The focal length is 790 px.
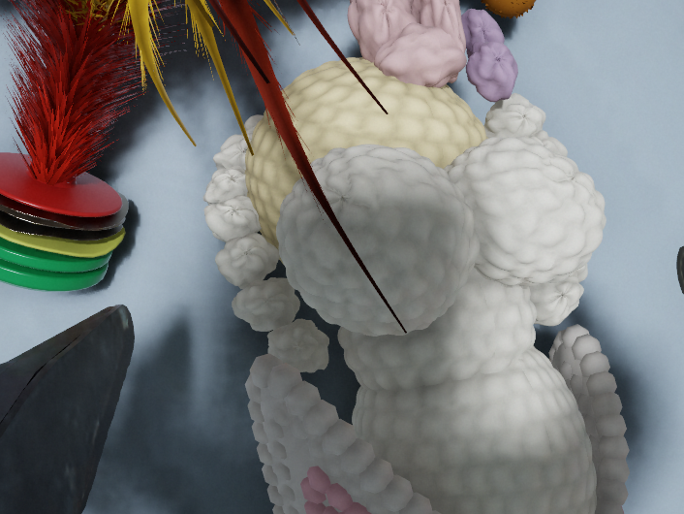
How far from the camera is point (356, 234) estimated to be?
121 millimetres

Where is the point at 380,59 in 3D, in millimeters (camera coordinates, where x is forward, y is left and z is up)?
(152, -7, 38)

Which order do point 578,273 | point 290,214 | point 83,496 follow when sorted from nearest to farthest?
point 83,496 → point 290,214 → point 578,273

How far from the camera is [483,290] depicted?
14.2 centimetres

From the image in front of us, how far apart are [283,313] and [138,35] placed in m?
0.059

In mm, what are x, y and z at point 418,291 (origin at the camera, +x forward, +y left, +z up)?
(122, -12, -5)

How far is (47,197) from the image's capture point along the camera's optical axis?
163mm

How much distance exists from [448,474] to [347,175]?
0.056 m

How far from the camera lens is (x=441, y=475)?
0.138 metres

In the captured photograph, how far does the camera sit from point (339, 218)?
122mm

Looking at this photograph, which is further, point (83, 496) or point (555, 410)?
point (555, 410)

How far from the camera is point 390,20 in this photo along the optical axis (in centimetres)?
15.1

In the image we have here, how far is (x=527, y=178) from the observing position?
0.132 m

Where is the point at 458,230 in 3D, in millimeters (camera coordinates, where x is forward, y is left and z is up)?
(126, -19, 4)

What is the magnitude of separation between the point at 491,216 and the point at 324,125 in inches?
1.43

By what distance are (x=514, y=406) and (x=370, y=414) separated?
0.028m

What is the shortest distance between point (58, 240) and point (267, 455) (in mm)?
66

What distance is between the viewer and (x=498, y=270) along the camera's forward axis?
13.9 cm

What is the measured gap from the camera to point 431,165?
13.0cm

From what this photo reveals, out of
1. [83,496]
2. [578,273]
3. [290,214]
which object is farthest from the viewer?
[578,273]

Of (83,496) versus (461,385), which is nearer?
(83,496)
